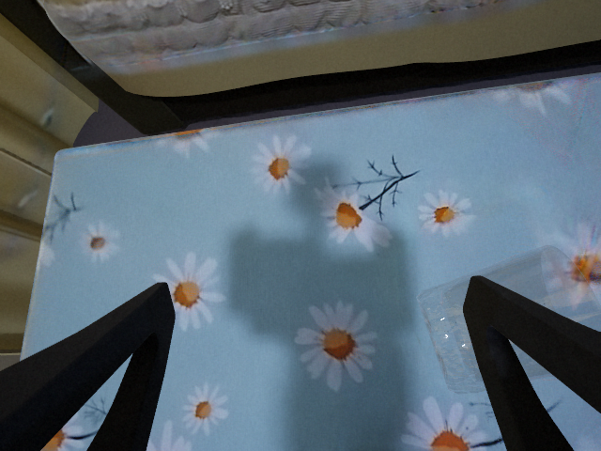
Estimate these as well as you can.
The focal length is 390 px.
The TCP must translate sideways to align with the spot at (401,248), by 76 mm right.
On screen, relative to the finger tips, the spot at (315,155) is higher.
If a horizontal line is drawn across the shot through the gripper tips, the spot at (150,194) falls above it.
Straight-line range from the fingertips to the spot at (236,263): 228 mm.
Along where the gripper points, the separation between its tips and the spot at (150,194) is 246 mm.
